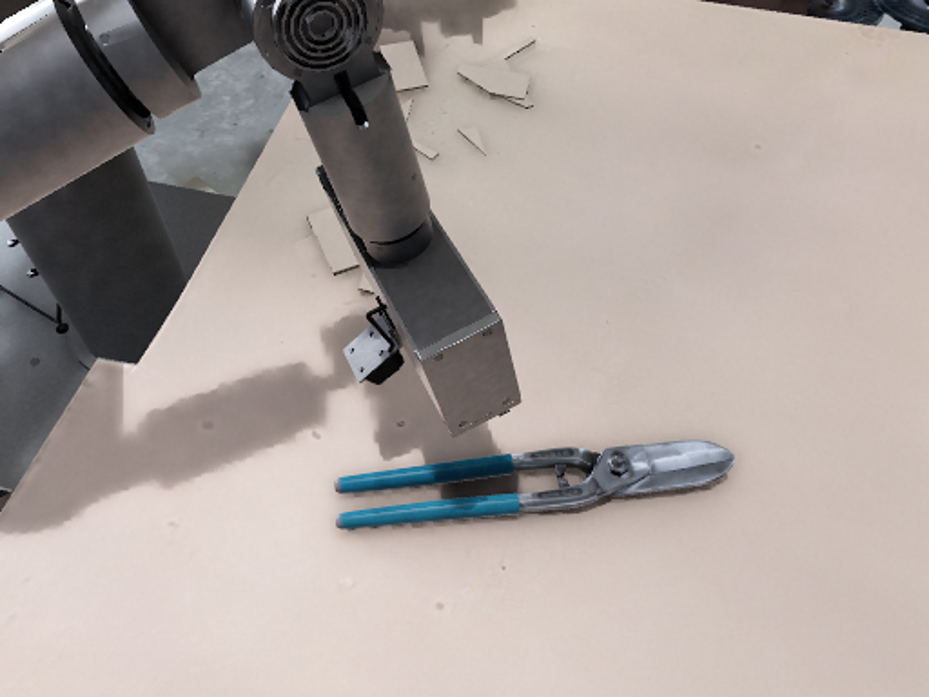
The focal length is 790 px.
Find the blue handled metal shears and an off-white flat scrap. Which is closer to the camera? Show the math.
Blue handled metal shears: pixel (672, 461), depth: about 55.2 cm
Off-white flat scrap: pixel (503, 84), depth: about 79.4 cm
Depths: 55.2 < 79.4
Closer: blue handled metal shears
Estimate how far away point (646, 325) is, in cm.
64.3
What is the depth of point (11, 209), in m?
0.325
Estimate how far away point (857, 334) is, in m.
0.640
